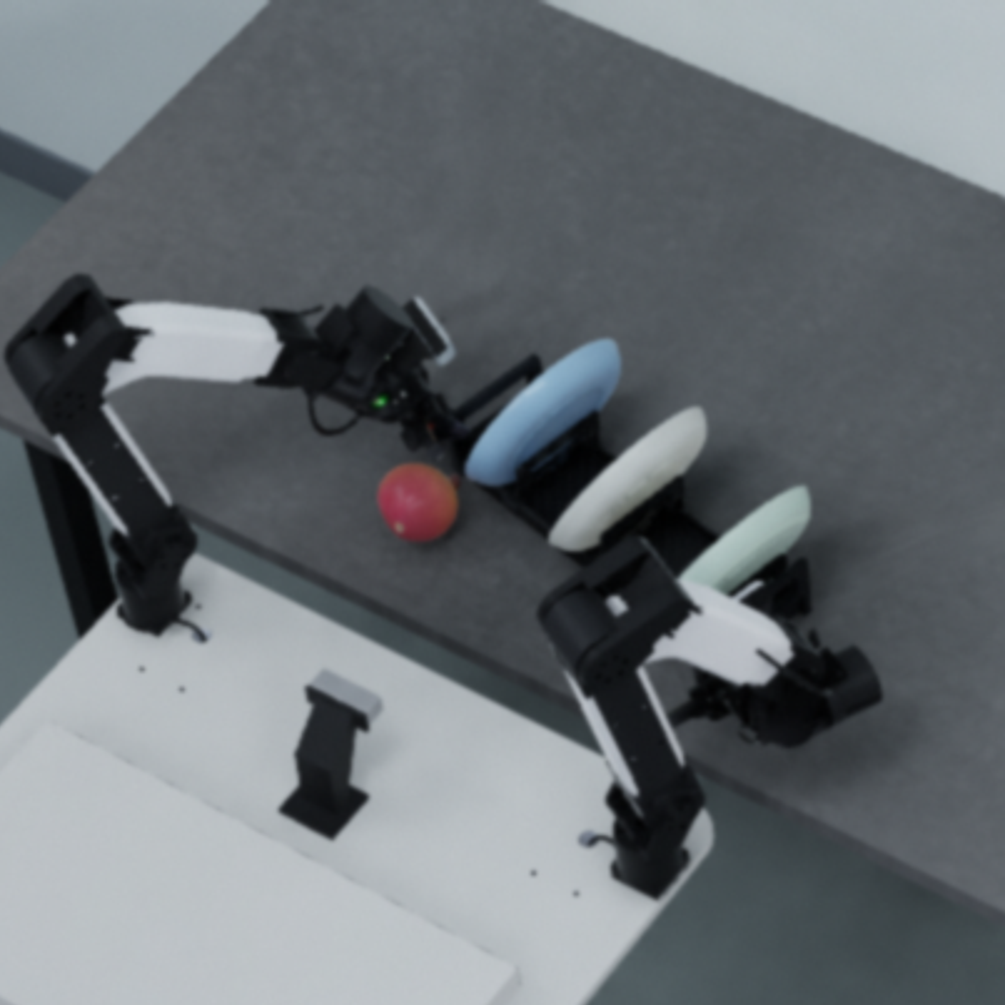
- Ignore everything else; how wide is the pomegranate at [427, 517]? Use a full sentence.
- The width of the pomegranate at [427, 517] is 0.08 m.
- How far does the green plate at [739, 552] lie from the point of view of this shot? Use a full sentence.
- Along the camera's viewing axis, the green plate at [739, 552] is 4.25 m out.
